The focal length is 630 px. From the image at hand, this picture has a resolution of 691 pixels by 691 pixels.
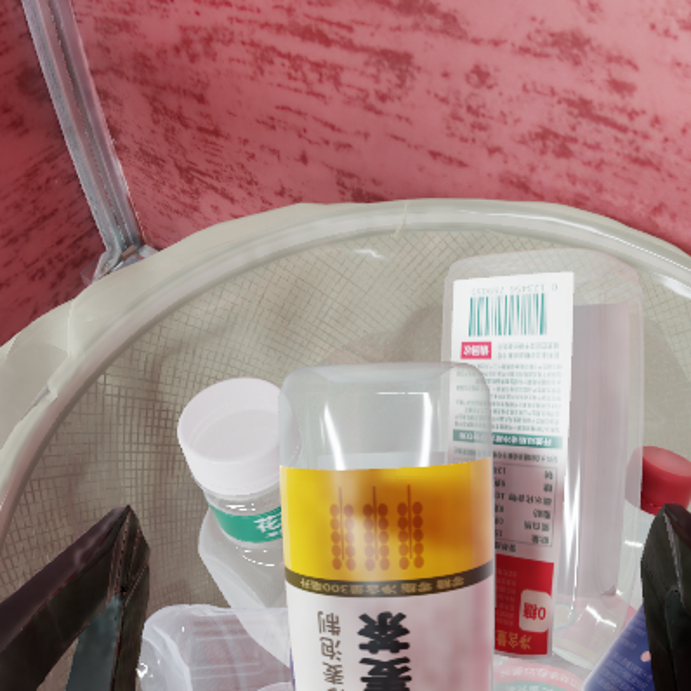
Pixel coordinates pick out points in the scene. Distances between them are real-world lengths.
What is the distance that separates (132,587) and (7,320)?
63.4 centimetres

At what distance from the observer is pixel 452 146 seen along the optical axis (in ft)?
1.123

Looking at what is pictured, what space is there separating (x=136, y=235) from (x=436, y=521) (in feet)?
2.117

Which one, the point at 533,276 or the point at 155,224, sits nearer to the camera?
the point at 533,276

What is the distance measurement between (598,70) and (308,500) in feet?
0.762

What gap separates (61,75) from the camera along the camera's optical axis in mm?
523

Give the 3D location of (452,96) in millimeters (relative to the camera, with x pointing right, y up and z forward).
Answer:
(56, 135, 318)

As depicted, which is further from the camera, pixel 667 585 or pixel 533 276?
pixel 533 276

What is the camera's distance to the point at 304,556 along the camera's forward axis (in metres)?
0.144

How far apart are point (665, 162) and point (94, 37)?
0.498 meters

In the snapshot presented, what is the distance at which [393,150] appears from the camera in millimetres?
374

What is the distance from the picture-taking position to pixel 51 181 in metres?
0.605

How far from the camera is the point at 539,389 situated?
0.544ft

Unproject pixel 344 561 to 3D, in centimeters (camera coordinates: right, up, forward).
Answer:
(-0.1, -4.9, 13.8)

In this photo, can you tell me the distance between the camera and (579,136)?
28.4 centimetres

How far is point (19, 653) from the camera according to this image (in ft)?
0.211
